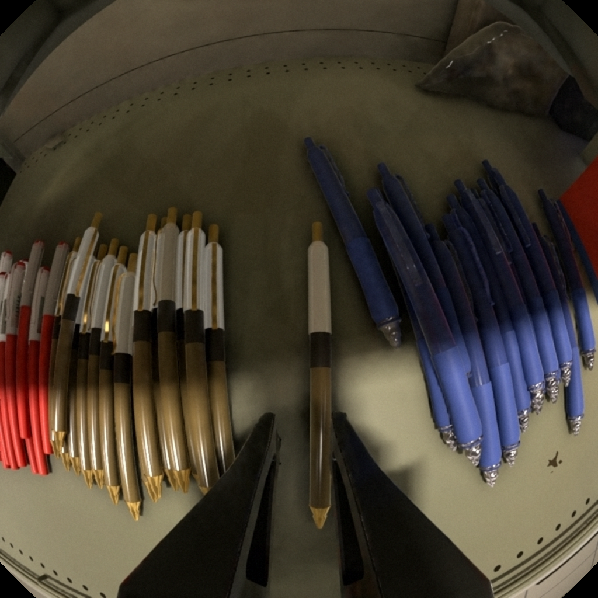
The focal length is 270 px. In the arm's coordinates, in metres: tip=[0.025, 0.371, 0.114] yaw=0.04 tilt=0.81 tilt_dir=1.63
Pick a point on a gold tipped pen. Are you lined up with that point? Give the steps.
Gold tipped pen: at (317, 365)
Going straight down, the gripper lands at: (304, 418)
Gap right in the image ~ 0.006 m
Gap up in the image ~ 0.023 m
Image right, in the arm's axes = (cos(yaw), sin(yaw)) = (cos(0.04), sin(0.04)) = (0.999, 0.040)
Image up, in the arm's axes = (-sin(yaw), cos(yaw)) = (-0.040, 0.999)
Move = gap right * image right + gap up * image up = 0.006 * (0.999, 0.040) + 0.023 * (-0.040, 0.999) = (0.005, 0.023) m
Goal = tip + move = (0.025, 0.371) + (0.005, 0.023) = (0.030, 0.394) m
Distance to move = sqrt(0.005**2 + 0.023**2) = 0.024 m
Lined up (within 0.02 m)? 0.024 >= 0.02, so no
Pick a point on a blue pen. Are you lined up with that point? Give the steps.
Blue pen: at (383, 295)
Going straight down, the gripper lands at: (304, 418)
Gap right in the image ~ 0.036 m
Gap up in the image ~ 0.052 m
Image right, in the arm's axes = (cos(yaw), sin(yaw)) = (cos(0.04), sin(0.04)) = (0.999, 0.040)
Image up, in the arm's axes = (-sin(yaw), cos(yaw)) = (-0.040, 0.999)
Move = gap right * image right + gap up * image up = 0.036 * (0.999, 0.040) + 0.052 * (-0.040, 0.999) = (0.034, 0.053) m
Goal = tip + move = (0.025, 0.371) + (0.034, 0.053) = (0.059, 0.424) m
Distance to move = sqrt(0.034**2 + 0.053**2) = 0.063 m
Lined up (within 0.02 m)? 0.063 >= 0.02, so no
